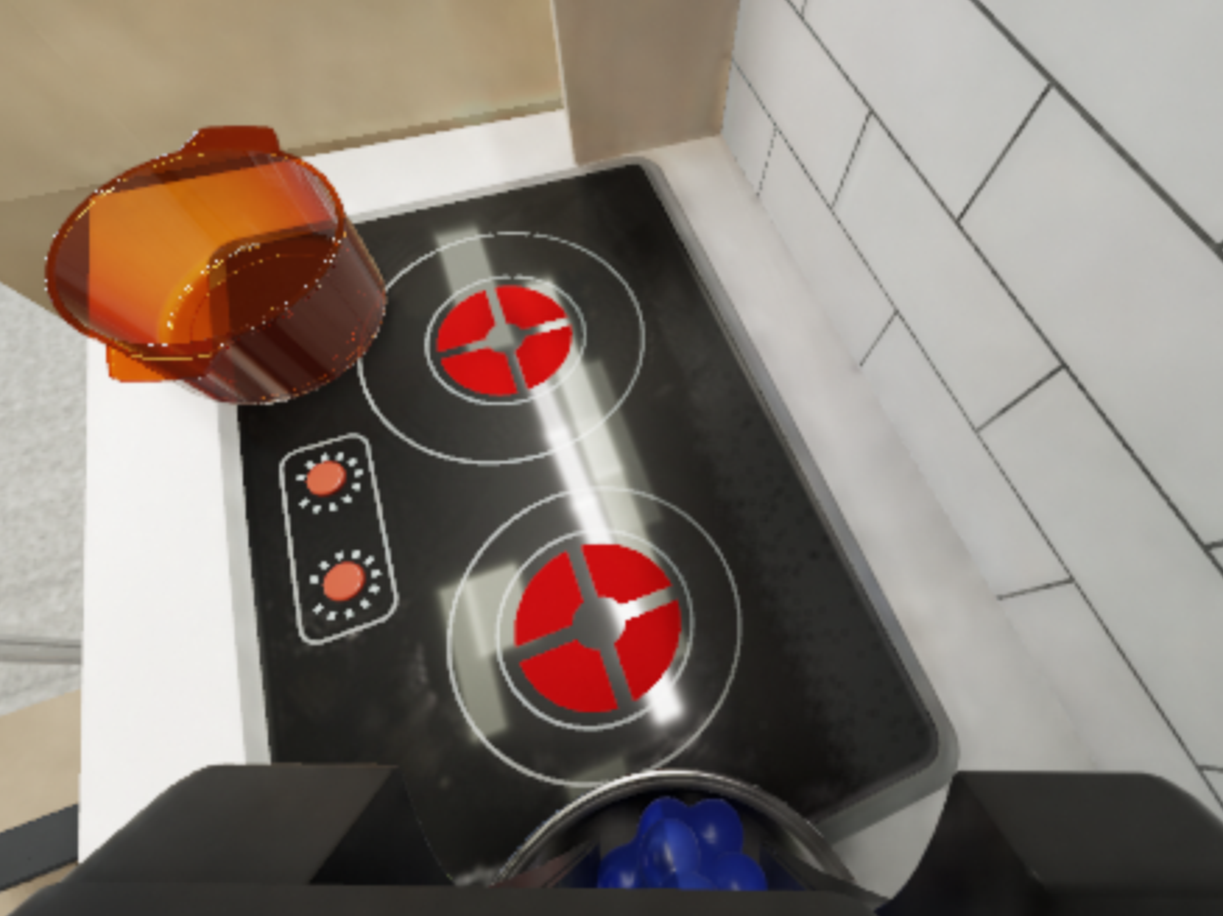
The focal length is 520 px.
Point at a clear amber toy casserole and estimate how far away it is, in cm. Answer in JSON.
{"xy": [202, 277], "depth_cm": 20.2}
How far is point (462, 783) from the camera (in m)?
0.146
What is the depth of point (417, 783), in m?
0.145
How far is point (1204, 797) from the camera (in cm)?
13.1
